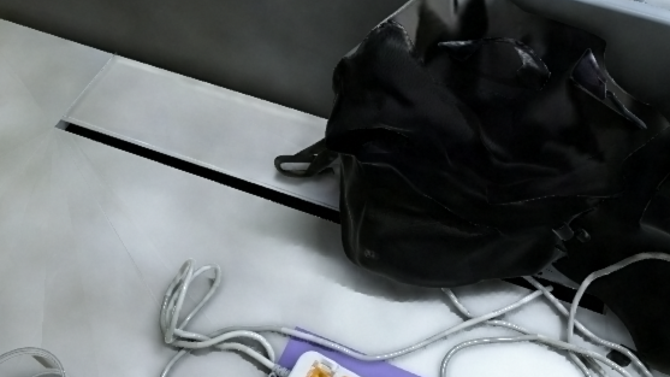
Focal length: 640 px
The width of the black bag at column 500, row 134 is about 14 inches.
The coiled white cable at column 171, row 330 is at a depth of 33 inches.
The distance of the black bag at column 500, row 134 from the coiled white cable at column 171, row 330 is about 19 inches.
